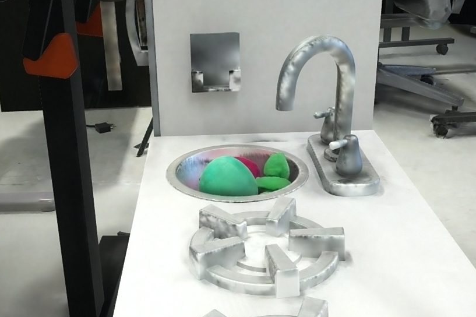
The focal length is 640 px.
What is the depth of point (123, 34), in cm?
237.1
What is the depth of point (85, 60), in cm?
240.6
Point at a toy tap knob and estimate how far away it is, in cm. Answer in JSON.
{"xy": [350, 165], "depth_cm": 68.3}
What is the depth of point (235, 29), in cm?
81.7
